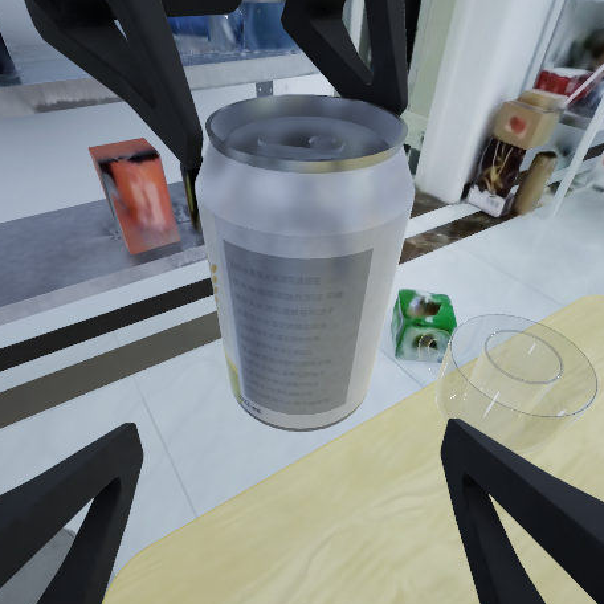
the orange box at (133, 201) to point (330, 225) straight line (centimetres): 86
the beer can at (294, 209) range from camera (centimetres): 10
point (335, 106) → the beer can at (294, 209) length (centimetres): 6
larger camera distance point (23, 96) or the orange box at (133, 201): orange box at (133, 201)
